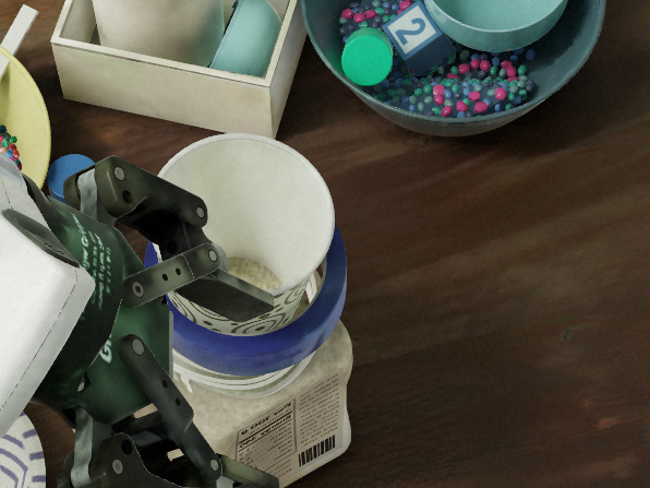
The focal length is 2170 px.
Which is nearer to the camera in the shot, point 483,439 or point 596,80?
point 483,439

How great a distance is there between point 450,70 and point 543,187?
9.5 centimetres

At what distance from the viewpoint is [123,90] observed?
127.3 cm

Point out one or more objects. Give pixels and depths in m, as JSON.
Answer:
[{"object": "blue ring", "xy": [238, 354], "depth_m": 1.025}, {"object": "number block", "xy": [418, 42], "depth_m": 1.270}]

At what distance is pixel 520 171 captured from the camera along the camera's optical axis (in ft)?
4.177

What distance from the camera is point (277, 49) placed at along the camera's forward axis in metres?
1.242

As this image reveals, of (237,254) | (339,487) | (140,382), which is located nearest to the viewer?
(140,382)

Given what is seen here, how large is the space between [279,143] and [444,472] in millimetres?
253

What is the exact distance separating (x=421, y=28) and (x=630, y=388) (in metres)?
0.244

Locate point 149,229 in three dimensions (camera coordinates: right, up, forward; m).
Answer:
(-0.072, 0.006, 0.895)

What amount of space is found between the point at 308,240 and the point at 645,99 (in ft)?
1.079

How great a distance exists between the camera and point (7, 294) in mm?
711

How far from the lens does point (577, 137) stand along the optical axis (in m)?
1.284

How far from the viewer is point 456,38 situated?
1264 mm

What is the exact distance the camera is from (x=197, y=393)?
1068 mm

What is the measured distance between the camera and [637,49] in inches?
51.68

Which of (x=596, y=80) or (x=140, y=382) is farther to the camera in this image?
(x=596, y=80)

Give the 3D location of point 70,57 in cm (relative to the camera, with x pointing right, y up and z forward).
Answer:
(-14.7, 10.8, 125.6)
